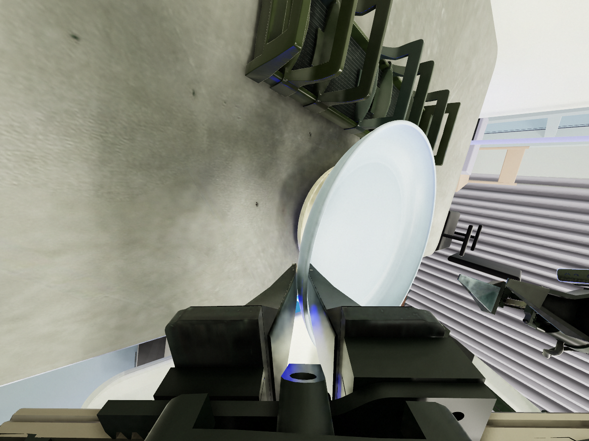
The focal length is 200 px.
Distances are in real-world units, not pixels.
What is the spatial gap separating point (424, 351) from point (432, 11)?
23.33 inches

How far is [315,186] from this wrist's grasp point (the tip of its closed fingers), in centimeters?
15.1

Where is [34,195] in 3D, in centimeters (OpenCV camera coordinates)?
(-17.7, -1.7, 13.4)

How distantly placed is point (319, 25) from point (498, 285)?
49.1 cm

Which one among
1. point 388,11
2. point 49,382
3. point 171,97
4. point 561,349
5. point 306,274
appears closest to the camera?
point 306,274

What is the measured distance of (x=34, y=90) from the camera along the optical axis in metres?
0.124

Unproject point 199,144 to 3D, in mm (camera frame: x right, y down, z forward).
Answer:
(-90, -73, 188)

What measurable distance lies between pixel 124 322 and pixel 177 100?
209 mm

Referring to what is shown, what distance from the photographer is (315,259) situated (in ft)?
0.475

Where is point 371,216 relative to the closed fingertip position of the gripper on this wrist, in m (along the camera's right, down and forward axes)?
(0.065, -0.039, 0.045)

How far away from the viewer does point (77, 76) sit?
5.24 inches

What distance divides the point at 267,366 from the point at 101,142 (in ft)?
0.627

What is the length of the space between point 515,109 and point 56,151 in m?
1.702

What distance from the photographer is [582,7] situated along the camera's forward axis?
526 mm

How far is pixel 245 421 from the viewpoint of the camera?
46mm

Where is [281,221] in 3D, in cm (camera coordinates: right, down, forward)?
(-1.8, 0.1, 27.4)

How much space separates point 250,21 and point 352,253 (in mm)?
240

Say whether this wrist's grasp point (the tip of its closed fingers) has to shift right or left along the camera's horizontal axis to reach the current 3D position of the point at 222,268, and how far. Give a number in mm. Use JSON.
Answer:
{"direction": "left", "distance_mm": 90}

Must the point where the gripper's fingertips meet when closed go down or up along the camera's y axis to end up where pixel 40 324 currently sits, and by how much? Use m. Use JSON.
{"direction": "down", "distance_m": 0.045}

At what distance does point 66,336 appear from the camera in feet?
0.533

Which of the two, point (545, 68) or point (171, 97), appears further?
point (545, 68)

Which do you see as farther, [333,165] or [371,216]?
[333,165]

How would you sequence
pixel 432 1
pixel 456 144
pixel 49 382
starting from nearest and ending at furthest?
pixel 432 1
pixel 456 144
pixel 49 382

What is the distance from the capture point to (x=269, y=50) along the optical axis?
0.164m

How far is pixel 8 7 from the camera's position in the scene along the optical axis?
4.41 inches

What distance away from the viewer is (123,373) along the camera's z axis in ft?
0.668

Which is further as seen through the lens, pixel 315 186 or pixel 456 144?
pixel 456 144
